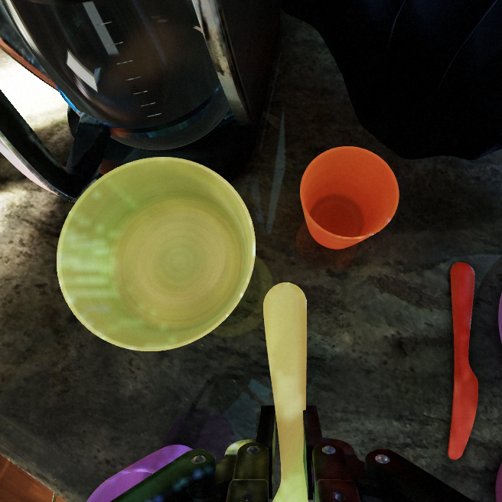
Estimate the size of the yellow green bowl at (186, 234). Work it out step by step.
Real span ~ 12.1 cm
Edge pixels: (84, 325), (227, 182)
Apparent span = sqrt((227 - 84)**2 + (325 - 182)**2) = 202 px
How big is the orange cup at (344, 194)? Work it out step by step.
Real span ~ 7.8 cm
Edge pixels: (304, 215), (392, 171)
Apparent span = sqrt((392 - 304)**2 + (215 - 171)**2) = 98 px
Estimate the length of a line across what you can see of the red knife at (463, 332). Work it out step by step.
Real span ~ 16.8 cm
Edge pixels: (462, 453), (465, 263)
Apparent span = sqrt((465 - 462)**2 + (453 - 263)**2) = 190 px
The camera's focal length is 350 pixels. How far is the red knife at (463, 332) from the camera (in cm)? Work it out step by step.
Depth = focal length * real span / apparent span = 350 * 16.8 / 190 = 30.9 cm
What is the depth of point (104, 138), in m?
0.289
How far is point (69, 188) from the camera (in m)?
0.278
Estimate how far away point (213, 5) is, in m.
0.187
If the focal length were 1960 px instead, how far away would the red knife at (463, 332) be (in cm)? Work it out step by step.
Depth = focal length * real span / apparent span = 1960 * 16.8 / 190 = 173.3 cm
